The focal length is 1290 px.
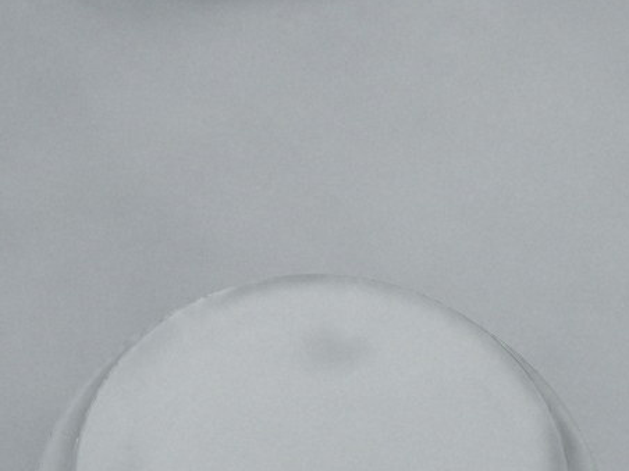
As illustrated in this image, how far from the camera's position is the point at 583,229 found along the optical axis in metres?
0.396

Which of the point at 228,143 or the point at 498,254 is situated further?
the point at 228,143

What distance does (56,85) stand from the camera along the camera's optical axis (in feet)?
1.416

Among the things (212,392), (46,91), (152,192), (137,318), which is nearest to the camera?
(212,392)

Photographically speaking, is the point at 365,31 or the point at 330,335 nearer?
the point at 330,335

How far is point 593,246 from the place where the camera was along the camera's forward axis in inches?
15.42

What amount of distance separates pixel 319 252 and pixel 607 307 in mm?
86

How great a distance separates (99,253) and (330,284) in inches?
7.31

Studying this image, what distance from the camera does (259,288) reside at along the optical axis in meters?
0.209

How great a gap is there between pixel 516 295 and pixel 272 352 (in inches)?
7.42

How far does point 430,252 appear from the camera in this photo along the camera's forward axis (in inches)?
15.28

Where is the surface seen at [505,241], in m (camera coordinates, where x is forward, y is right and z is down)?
(0.392, 0.058, 0.002)

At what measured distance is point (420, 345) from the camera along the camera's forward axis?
0.203m

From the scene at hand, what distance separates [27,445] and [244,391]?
0.159 metres

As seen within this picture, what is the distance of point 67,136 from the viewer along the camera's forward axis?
415 millimetres

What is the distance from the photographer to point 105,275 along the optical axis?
377 millimetres

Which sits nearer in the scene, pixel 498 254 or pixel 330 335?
pixel 330 335

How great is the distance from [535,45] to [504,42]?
0.011 metres

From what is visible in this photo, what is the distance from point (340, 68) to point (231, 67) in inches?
1.46

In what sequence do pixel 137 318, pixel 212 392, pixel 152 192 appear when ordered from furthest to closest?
pixel 152 192, pixel 137 318, pixel 212 392

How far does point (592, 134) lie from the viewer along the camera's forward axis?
1.393 feet

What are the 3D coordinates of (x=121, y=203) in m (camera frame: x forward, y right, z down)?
(0.397, -0.059, -0.010)

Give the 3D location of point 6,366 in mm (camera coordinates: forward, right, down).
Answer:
(355, -85, 36)
